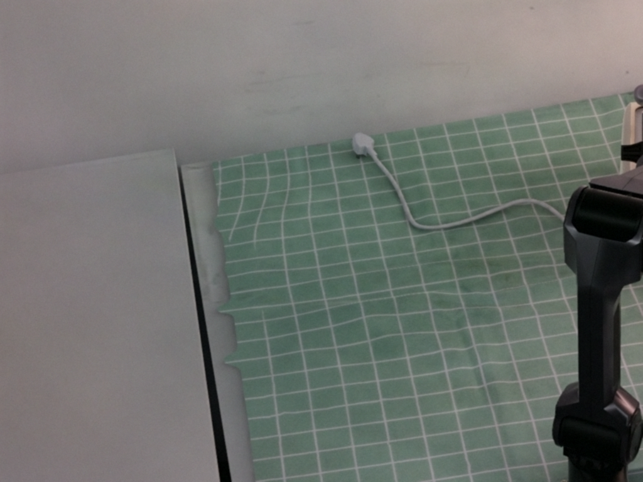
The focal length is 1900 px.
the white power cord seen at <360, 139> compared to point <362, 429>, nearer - Point <362, 429>.
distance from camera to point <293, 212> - 2.84 m.
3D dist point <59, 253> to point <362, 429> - 0.58 m.
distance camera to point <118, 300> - 2.68 m.
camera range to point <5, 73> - 2.84 m.
